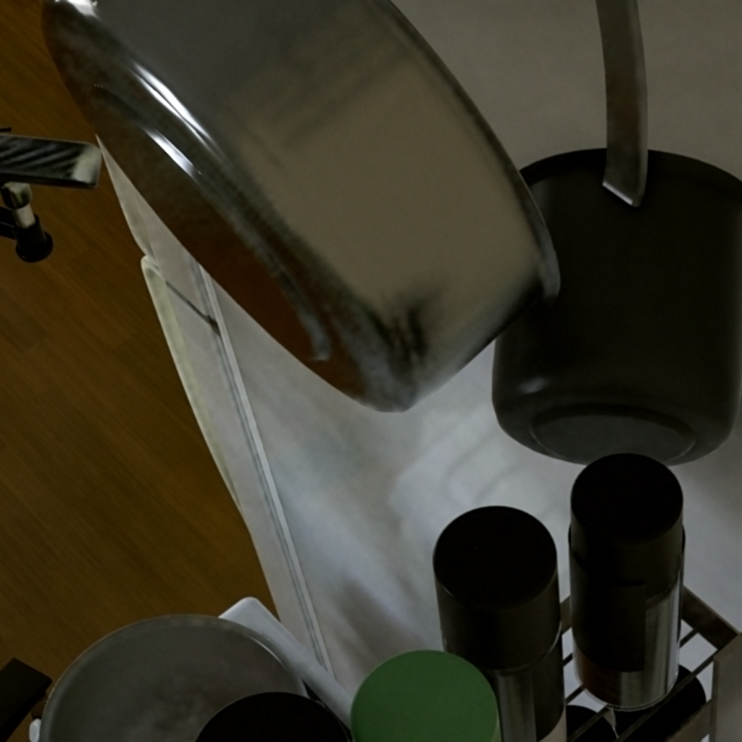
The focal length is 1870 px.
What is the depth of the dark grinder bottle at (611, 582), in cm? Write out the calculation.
Real size ≈ 4.5 cm
Edge pixels: (569, 582), (683, 582)
Size in the image = 683 - 569 = 114 px
Depth = focal length × real size / size in the image = 1870 × 4.5 / 114 = 73.8 cm
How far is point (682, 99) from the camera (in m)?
1.008
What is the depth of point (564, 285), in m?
0.853
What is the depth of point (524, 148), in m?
1.001
